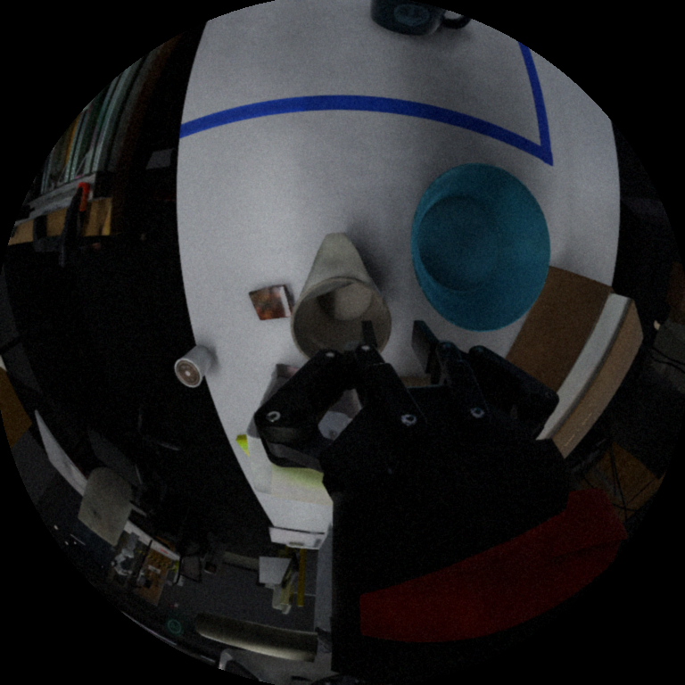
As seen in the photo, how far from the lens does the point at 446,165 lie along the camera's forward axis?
0.210m

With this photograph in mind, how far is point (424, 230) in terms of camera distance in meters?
0.245

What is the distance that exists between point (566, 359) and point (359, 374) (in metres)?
0.274

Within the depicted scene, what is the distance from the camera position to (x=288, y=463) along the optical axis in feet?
0.286

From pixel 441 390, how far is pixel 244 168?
11.72 inches

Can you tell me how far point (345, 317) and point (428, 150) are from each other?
0.760ft

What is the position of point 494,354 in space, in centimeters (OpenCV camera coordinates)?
(8.4, 0.7, 11.4)

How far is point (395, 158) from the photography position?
0.210 meters

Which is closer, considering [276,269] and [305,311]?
[305,311]

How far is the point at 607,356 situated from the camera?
145 mm

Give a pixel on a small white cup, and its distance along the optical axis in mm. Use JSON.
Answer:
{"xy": [196, 364], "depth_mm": 282}

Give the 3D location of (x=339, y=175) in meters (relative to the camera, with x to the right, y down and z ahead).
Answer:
(-0.003, -0.185, 0.222)

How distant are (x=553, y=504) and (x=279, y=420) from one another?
0.082 meters

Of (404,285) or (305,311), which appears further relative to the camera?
(404,285)

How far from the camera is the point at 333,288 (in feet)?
0.590

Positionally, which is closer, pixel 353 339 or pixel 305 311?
pixel 305 311

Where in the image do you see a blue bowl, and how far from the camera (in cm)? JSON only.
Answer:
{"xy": [499, 226], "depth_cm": 23.2}

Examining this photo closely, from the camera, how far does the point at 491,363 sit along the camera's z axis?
10.8 centimetres

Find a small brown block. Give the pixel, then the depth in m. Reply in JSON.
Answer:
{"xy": [268, 304], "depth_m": 0.275}

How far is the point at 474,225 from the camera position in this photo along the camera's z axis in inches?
9.38
